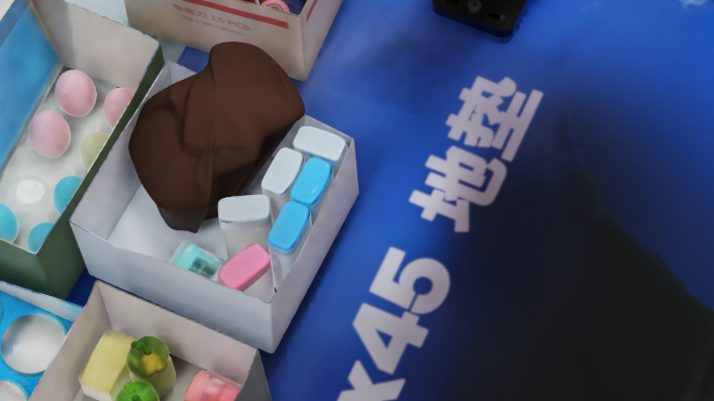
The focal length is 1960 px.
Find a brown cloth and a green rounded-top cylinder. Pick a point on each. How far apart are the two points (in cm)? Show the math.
Brown cloth: pixel (194, 128), depth ≈ 138.5 cm
Green rounded-top cylinder: pixel (147, 356), depth ≈ 134.6 cm
Offset across the image ≈ 15.9 cm
Depth offset = 138.5 - 134.6 = 3.9 cm
Total distance = √(offset across the image² + depth offset²) = √(15.9² + 3.9²) = 16.4 cm
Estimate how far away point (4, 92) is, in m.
1.460
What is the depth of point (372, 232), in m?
1.452
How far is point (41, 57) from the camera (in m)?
1.494
